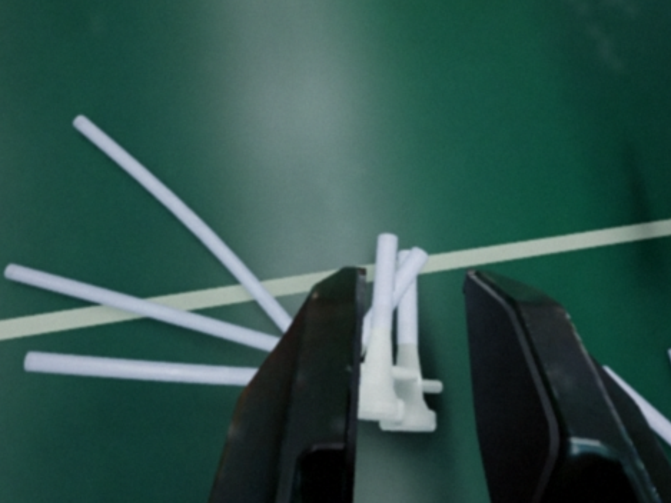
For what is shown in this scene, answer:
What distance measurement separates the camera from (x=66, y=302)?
132mm

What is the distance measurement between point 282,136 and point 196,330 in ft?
0.192

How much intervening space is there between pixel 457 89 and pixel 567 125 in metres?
0.036

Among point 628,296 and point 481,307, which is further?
point 628,296

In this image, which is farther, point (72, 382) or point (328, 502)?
point (72, 382)

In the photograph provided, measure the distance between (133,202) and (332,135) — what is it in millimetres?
57

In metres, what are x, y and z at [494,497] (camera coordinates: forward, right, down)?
(0.075, 0.024, 0.037)

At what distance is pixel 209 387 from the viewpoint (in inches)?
5.09

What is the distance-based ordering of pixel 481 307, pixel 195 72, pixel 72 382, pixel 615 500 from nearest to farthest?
pixel 615 500 → pixel 481 307 → pixel 72 382 → pixel 195 72

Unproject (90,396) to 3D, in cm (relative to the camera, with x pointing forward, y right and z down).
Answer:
(12.6, -5.9, 3.5)

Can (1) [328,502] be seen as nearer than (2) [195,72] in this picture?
Yes

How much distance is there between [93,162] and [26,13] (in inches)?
1.91

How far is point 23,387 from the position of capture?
126 mm

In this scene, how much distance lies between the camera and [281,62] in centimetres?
15.5

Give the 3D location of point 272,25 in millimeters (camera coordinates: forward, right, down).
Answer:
(158, -18, -67)

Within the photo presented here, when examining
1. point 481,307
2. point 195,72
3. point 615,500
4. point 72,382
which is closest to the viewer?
point 615,500

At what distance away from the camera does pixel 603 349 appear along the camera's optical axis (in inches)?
5.56

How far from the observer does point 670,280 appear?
149mm

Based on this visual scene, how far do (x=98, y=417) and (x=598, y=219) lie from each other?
5.75 inches

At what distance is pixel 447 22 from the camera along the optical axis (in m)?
0.164

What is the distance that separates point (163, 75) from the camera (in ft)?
0.493

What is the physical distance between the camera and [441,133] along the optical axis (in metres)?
0.154

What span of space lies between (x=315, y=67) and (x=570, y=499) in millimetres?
132
